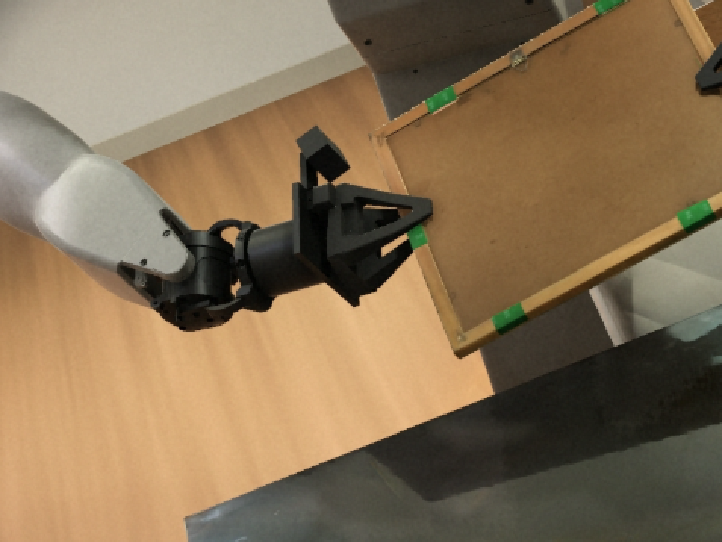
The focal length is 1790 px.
Compute the depth of the point at column 136, row 467 in camera coordinates. Don't use digits. Answer: three hundred twenty-seven centimetres
Which one is closer up, the point at column 397, row 230 or the point at column 138, row 510? Answer: the point at column 397, row 230
Say the depth of the point at column 721, row 194. Don't use digits. Answer: one hundred thirty centimetres
What is the distance between the point at column 138, row 510 and the point at column 136, row 467, measured point to point? Don't use digits. Answer: fifteen centimetres
How long would a straight line from the point at column 418, row 64 to the point at column 203, row 441 be? Don't use digits. Answer: one hundred seventy-four centimetres
How far into the scene is the point at column 274, row 418, counting from the camera? Don't use digits. Answer: three hundred twenty-six centimetres
